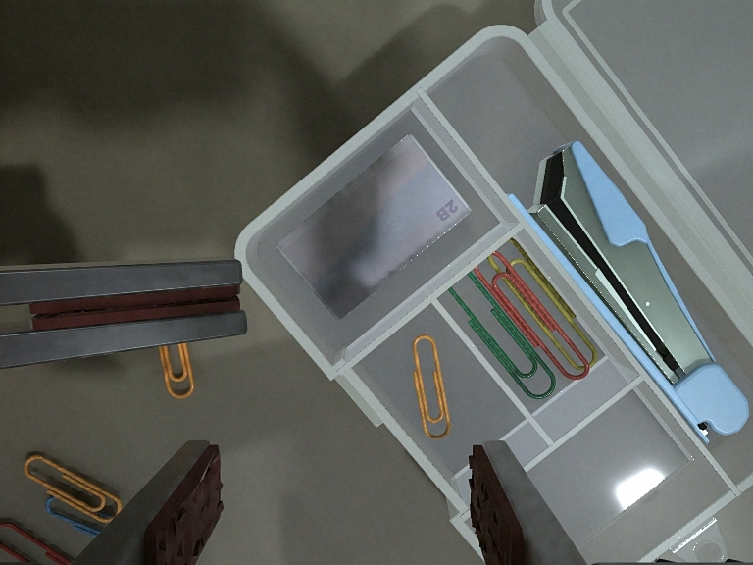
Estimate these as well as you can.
> I'm teleoperating. How do I nudge the gripper in its own frame to get to the orange paper clip at pixel column 89, row 483 in m? Return JSON. Count right and down and forward as positive.
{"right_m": -0.082, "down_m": 0.023, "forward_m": 0.052}
> Which way should I jog the tool to line it up with the blue paper clip at pixel column 93, row 530, left or right? Return JSON.
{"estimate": "left"}
> Approach-axis distance from fingertips to the eraser at pixel column 391, row 194, please. Answer in m. Return JSON.
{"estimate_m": 0.044}
